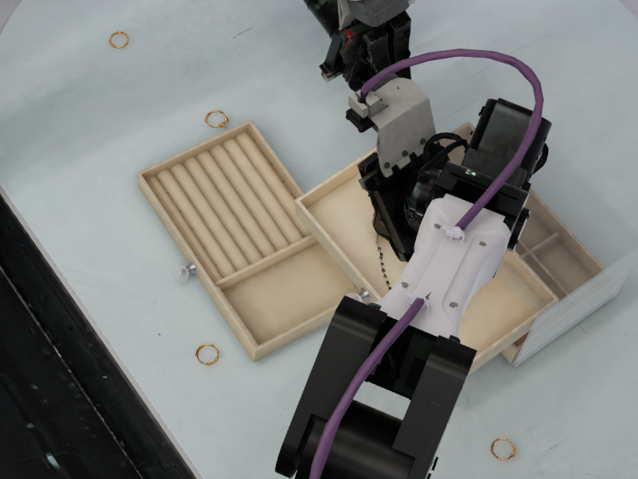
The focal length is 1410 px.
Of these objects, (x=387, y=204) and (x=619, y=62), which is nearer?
(x=387, y=204)

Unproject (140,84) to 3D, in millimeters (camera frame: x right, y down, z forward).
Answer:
(-188, -163, 1487)

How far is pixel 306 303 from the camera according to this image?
1.369m

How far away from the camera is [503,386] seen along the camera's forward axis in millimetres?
1345

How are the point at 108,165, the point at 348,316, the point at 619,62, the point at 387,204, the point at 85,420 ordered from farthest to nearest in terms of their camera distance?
the point at 619,62 → the point at 108,165 → the point at 85,420 → the point at 387,204 → the point at 348,316

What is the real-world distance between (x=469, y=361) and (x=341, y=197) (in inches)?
19.99

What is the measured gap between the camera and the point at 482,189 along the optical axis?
104.8cm

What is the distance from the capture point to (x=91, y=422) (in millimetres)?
1294

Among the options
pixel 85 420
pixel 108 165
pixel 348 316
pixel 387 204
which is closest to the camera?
pixel 348 316

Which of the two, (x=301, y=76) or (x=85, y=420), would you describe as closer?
(x=85, y=420)

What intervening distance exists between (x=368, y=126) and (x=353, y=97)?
1.33 inches

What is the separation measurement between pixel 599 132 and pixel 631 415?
12.73 inches

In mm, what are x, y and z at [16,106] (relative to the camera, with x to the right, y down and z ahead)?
(-313, -137, 1461)

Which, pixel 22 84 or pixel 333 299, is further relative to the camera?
pixel 22 84

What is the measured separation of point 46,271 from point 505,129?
51.4cm

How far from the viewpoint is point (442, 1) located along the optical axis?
1.575 m

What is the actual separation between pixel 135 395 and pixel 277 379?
0.447ft

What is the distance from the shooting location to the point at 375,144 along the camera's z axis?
1472 millimetres

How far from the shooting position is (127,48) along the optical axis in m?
1.509

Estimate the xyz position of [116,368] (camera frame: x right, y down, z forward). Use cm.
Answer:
(-19.3, 12.3, 134.4)

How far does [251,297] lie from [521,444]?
292 mm

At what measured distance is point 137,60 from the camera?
150.3 cm

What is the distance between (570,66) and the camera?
1.543 m
